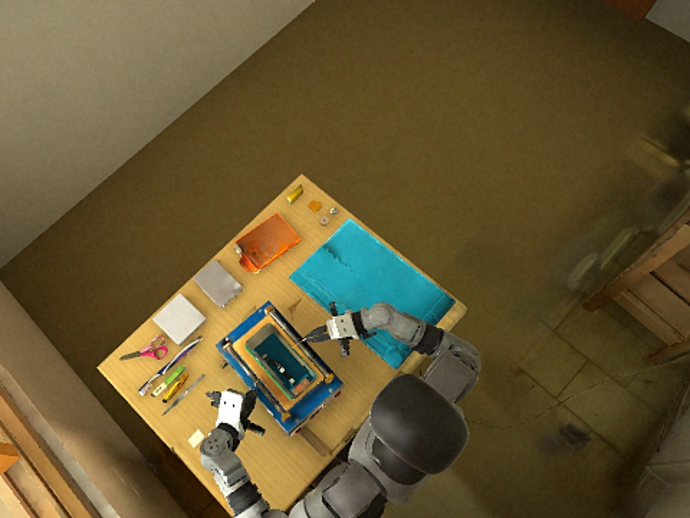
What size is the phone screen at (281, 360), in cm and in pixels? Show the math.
Real size: about 16.6 cm
Edge pixels: (256, 332), (306, 389)
Apparent size = sqrt((306 - 256)^2 + (389 - 332)^2) = 76 px
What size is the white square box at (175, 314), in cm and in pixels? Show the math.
Real size: about 9.8 cm
Edge pixels: (166, 305), (193, 332)
Apparent size = sqrt((193 - 166)^2 + (332 - 305)^2) = 38 px
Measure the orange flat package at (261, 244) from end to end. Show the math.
Real size: about 16.2 cm
Edge pixels: (238, 261), (290, 225)
Apparent size = sqrt((290 - 238)^2 + (261 - 225)^2) = 63 px
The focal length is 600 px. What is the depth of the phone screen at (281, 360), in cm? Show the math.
Depth = focal length * real size / apparent size = 600 * 16.6 / 76 = 131.1 cm
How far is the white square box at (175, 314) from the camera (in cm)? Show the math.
Depth = focal length * real size / apparent size = 600 * 9.8 / 38 = 154.7 cm
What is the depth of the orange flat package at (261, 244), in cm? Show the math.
Depth = focal length * real size / apparent size = 600 * 16.2 / 63 = 154.3 cm
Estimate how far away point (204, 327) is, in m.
1.469
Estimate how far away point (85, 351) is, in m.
2.247
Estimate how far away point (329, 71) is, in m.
2.681
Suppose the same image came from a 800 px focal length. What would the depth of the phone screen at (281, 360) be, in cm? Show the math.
Depth = focal length * real size / apparent size = 800 * 16.6 / 76 = 174.7 cm
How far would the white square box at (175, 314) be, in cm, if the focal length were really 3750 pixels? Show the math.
Depth = focal length * real size / apparent size = 3750 * 9.8 / 38 = 967.1 cm
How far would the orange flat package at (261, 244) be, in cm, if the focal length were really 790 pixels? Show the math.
Depth = focal length * real size / apparent size = 790 * 16.2 / 63 = 203.1 cm
